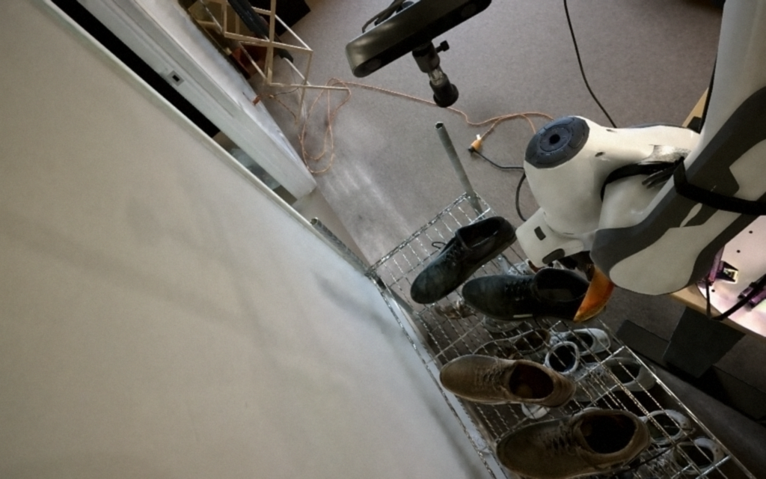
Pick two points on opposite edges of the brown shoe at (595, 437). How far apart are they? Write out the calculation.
True span: about 11.4 cm
Endpoints: (594, 410), (597, 474)
Apparent span = sqrt((597 - 594)^2 + (474 - 410)^2) = 64 px
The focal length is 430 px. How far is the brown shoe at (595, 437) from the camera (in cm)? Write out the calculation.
Distance = focal length * true span / apparent span = 430 * 11.4 / 64 = 76.6 cm
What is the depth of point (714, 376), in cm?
118.4
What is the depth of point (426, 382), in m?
1.23
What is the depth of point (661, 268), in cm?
38.7
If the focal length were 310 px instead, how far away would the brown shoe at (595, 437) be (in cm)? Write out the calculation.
Distance = focal length * true span / apparent span = 310 * 11.4 / 64 = 55.2 cm
